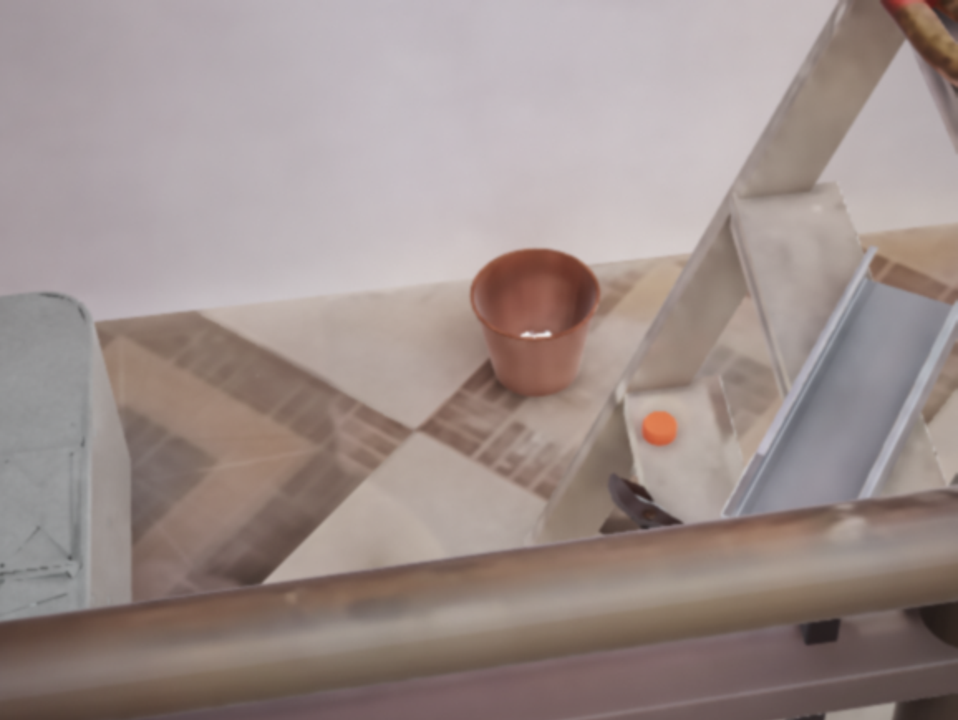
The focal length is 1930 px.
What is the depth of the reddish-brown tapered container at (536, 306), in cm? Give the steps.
Physical span ≈ 14.6 cm
Edges: (535, 248), (535, 396)
Span in the image = 396 - 248 = 148 px
Distance from the camera = focal length * physical span / span in the image = 1930 * 14.6 / 148 = 190.4 cm
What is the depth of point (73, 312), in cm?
167.2
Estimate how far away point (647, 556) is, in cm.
81.3
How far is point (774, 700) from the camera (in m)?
0.861
